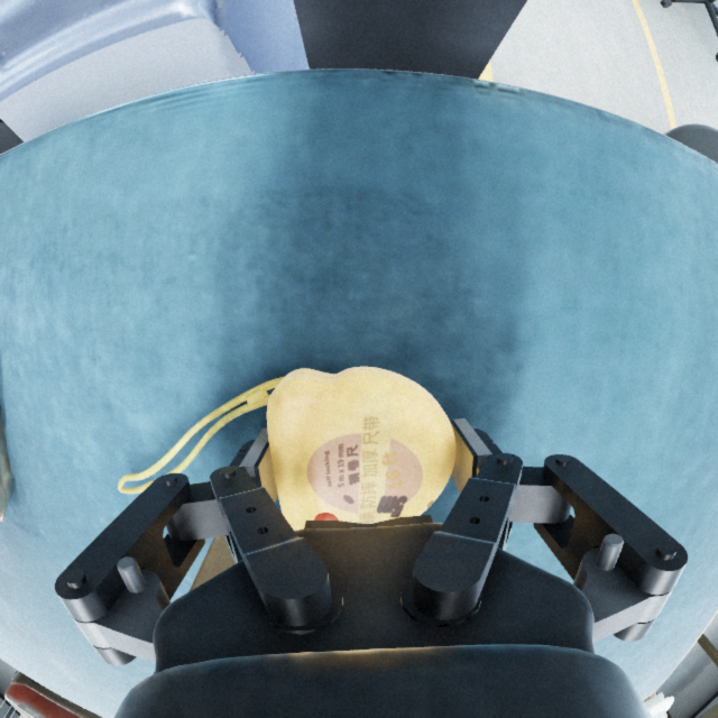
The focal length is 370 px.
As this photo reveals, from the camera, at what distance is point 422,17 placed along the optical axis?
162 mm

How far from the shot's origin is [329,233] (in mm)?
149

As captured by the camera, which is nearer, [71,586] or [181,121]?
[71,586]

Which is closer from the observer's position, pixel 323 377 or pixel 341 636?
pixel 341 636

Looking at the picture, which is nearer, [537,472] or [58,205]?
[537,472]

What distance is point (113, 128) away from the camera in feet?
0.44

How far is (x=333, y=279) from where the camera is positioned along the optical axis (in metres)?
0.15

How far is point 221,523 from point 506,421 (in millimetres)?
133

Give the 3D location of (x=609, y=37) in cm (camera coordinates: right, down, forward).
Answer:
(87.3, -112.0, 70.4)

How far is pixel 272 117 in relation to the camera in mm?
138

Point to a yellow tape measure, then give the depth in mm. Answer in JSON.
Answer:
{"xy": [371, 458], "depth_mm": 123}

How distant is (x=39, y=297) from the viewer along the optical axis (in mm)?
152

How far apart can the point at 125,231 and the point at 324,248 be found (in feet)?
0.33

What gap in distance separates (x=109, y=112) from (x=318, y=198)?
0.438 ft

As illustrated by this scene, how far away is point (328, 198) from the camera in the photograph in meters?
0.15

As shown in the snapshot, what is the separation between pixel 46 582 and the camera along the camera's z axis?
7.78 inches

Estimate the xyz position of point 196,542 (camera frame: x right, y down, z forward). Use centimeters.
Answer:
(-5.1, 5.8, 9.8)

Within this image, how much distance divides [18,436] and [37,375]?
58 millimetres
